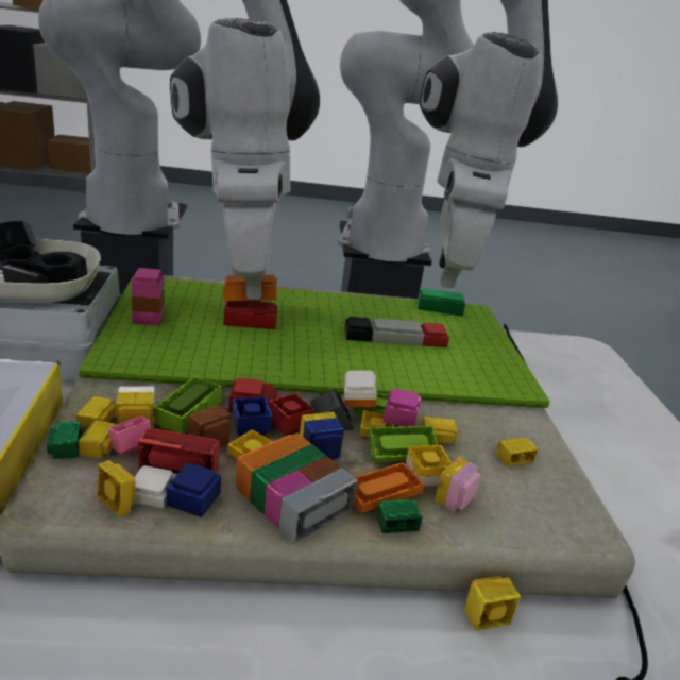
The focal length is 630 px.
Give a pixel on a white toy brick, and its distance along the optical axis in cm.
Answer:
[363, 395], 61.7 cm

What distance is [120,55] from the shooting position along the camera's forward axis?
103.4cm

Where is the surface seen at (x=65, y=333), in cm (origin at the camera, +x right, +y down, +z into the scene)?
(-30.0, -0.8, 68.6)

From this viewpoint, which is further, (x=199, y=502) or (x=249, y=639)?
(x=199, y=502)

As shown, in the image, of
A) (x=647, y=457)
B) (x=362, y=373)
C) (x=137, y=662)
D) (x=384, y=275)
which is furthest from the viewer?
(x=384, y=275)

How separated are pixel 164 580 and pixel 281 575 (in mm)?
92

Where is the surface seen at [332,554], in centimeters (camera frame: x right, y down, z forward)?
(-0.6, 16.5, 48.3)

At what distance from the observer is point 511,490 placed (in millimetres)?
570

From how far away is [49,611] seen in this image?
45.6cm

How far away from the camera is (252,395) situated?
0.617 m

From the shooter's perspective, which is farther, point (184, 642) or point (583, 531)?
point (583, 531)

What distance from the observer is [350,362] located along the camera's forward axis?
723mm

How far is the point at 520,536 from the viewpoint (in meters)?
0.520

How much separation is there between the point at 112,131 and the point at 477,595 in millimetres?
957

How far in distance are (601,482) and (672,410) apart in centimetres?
186.4

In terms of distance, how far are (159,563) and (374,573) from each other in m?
0.165

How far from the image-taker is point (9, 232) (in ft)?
2.341

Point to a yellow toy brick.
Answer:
[122,492]

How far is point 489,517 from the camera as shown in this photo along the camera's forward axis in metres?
0.534

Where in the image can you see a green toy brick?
(446,304)

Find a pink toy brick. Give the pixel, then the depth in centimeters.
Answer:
(396, 403), 60.6 centimeters
